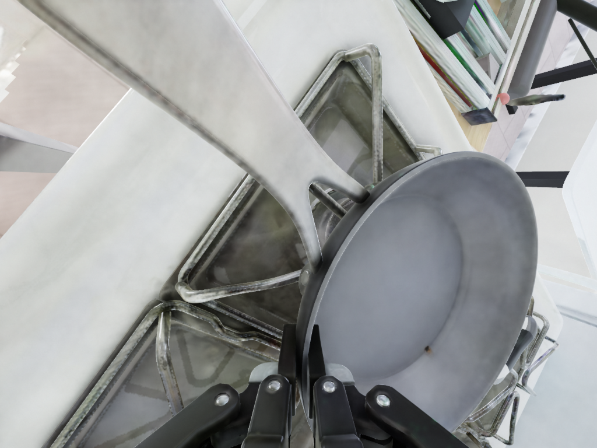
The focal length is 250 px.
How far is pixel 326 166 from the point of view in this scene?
0.085 m

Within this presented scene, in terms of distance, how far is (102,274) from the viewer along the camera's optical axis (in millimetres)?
138

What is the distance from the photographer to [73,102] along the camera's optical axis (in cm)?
78.2

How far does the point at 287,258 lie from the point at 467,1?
384mm

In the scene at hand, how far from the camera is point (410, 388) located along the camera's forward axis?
0.674 ft

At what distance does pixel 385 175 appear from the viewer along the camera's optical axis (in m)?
0.250

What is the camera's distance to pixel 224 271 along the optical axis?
7.53 inches

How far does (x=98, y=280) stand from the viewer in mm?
137

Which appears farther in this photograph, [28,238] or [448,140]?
[448,140]

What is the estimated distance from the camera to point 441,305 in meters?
0.219

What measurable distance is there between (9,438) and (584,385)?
78.7 centimetres

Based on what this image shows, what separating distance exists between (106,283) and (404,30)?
0.902 ft

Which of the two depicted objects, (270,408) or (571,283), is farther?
(571,283)

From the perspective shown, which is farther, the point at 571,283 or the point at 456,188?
the point at 571,283

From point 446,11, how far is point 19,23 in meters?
1.106

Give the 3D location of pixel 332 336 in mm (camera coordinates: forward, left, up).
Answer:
(172, -24, -79)

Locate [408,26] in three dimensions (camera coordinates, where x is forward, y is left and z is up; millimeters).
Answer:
(305, -136, 245)
